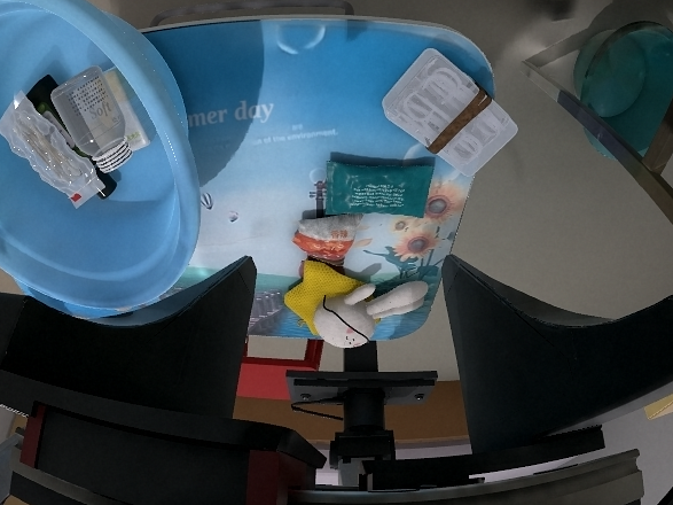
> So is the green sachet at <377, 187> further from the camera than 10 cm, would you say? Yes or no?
yes
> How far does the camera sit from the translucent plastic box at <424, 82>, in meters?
Depth: 0.210 m.
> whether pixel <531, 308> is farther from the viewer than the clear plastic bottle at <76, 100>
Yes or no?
no
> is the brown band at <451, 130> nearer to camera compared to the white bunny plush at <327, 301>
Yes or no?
yes
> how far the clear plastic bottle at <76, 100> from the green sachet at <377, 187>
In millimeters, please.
My estimate is 226 mm.
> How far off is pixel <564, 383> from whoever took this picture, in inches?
About 2.4 in from the camera.
